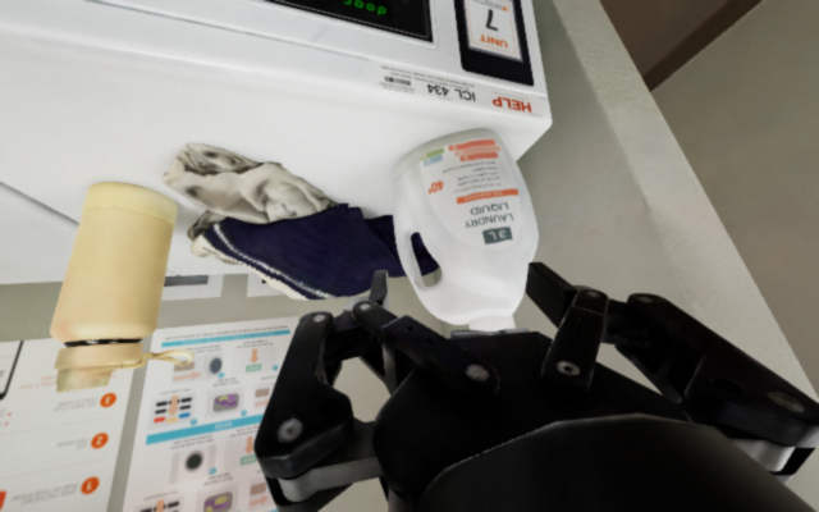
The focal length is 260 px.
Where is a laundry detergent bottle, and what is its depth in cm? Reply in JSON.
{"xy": [489, 188], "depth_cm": 31.6}
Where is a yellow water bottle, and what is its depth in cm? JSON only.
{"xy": [118, 292], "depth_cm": 32.1}
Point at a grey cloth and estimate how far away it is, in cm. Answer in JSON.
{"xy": [239, 177], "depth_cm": 33.6}
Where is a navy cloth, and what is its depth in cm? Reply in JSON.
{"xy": [324, 247], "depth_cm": 44.3}
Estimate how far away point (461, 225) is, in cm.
31.1
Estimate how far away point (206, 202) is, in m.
0.346
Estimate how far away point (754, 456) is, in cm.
6.8
